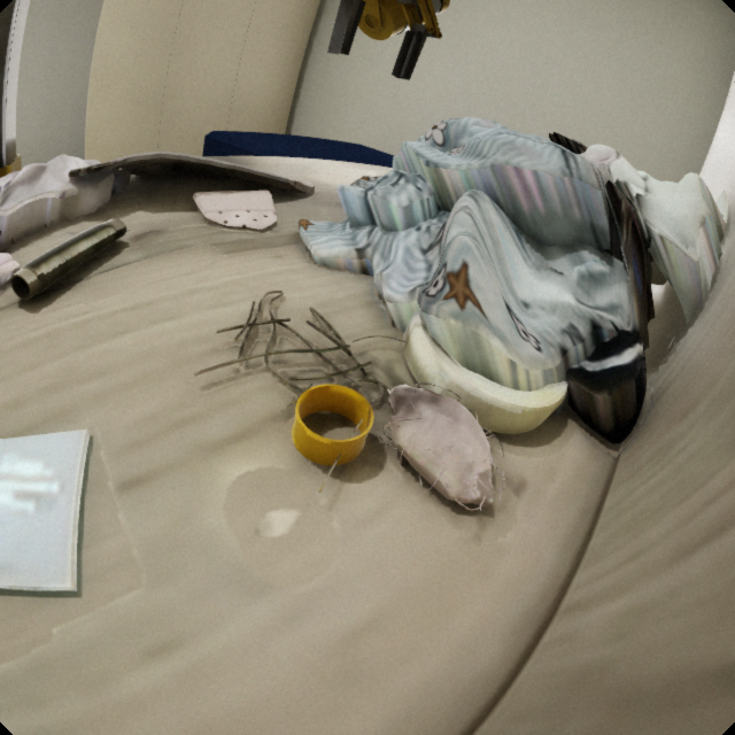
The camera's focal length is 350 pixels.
Which of the point at (383, 238) and the yellow ring at (307, 440) is at the front, depth-wise?
The yellow ring at (307, 440)
What depth does the camera see the tangled thin dark strands at (350, 354) at in cm?
11 cm
How far is the point at (374, 230) from me, looking through this camera in cm?
16 cm
does the point at (446, 168) sit closer to the lens than the point at (48, 543) does
(Y/N)
N
how far is it the tangled thin dark strands at (350, 354) to the yellow ring at (307, 440)
Use cm.
4 cm
Give the depth of the point at (710, 208) relative to the camera. Use cm.
10 cm
What's the z-distance of the point at (530, 162) from the camera in cm?
13 cm
